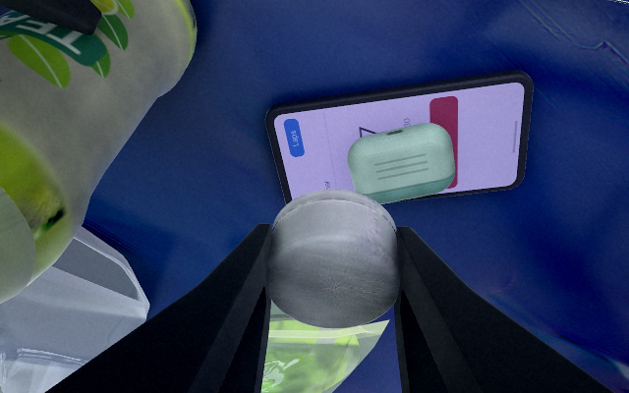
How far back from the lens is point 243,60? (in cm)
approx. 27.8 cm

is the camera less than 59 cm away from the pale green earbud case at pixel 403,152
yes

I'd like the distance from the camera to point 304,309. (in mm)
approx. 115 mm

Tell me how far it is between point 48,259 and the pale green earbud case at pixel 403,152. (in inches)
approx. 7.5 in

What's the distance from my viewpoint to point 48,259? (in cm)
approx. 13.7 cm

